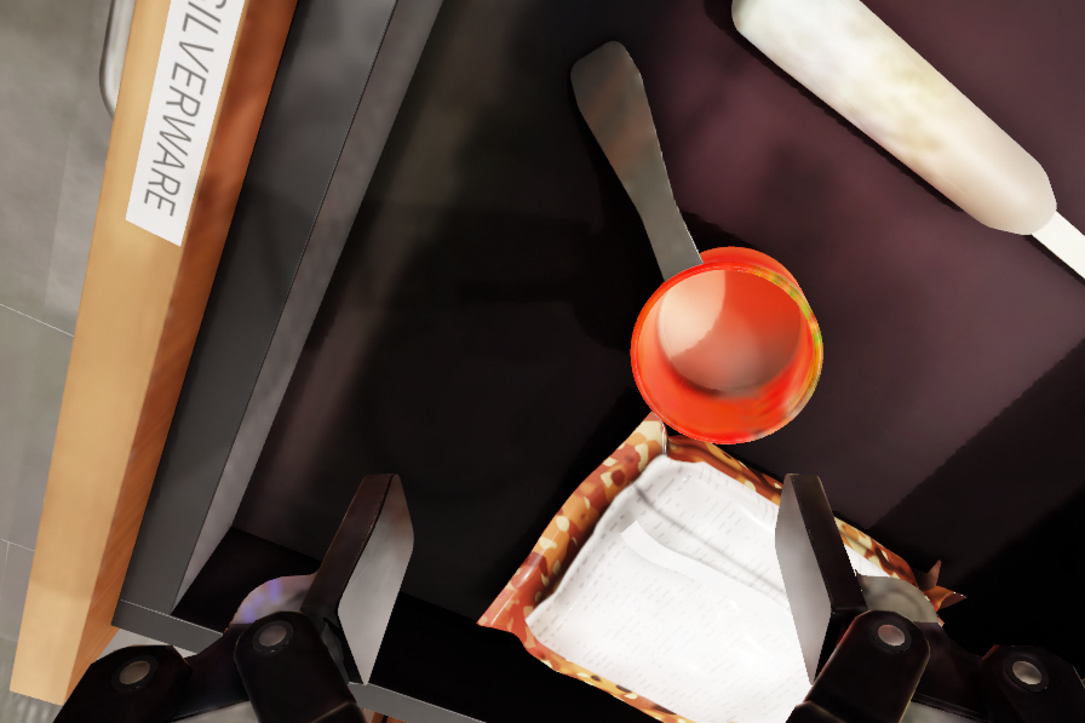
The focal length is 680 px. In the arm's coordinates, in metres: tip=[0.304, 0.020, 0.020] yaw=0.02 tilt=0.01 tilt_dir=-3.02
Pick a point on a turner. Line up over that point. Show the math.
Turner: at (794, 9)
Spot straight below the gripper: (606, 289)
Error right in the picture ≈ 0.050 m
Error up in the picture ≈ 0.088 m
Picture right, in the arm's axes = (cos(yaw), sin(yaw)) = (cos(0.02), sin(0.02)) = (1.000, 0.020)
Picture up, in the arm's axes = (-sin(yaw), cos(yaw)) = (-0.020, 1.000)
Move = error right × picture right + error up × picture up = 0.050 × (1.000, 0.020) + 0.088 × (-0.020, 1.000) = (0.048, 0.089) m
Goal = tip + move = (0.304, 0.020) + (0.048, 0.089) = (0.352, 0.109) m
Distance to move = √(0.048² + 0.089²) = 0.101 m
Lined up before moving (within 0.02 m)? 0.101 ≥ 0.02, so no
